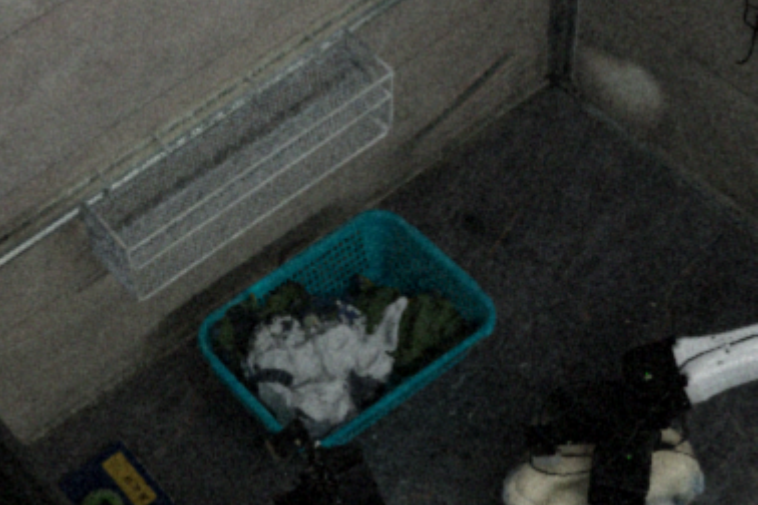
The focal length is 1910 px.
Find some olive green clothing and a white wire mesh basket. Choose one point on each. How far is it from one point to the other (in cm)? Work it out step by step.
Olive green clothing: pixel (233, 349), depth ~ 263.8 cm
White wire mesh basket: pixel (105, 229), depth ~ 237.2 cm
Offset across the image ~ 24.7 cm
Depth offset = 263.8 - 237.2 = 26.6 cm
Total distance = sqrt(offset across the image**2 + depth offset**2) = sqrt(24.7**2 + 26.6**2) = 36.3 cm
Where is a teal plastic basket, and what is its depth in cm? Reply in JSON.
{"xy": [377, 237], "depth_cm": 273.9}
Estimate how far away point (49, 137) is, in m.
2.324
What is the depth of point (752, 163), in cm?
275.1
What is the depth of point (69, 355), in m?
2.655
